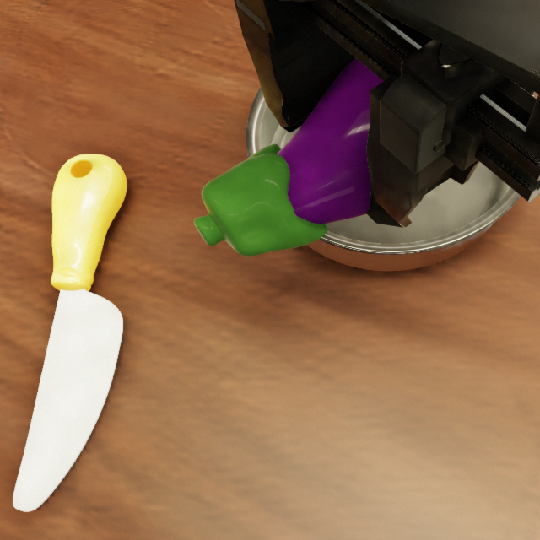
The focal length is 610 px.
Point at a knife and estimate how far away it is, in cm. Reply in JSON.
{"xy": [78, 234], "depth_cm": 22.0}
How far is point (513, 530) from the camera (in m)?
0.176
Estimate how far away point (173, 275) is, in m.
0.225
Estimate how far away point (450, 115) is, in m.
0.105
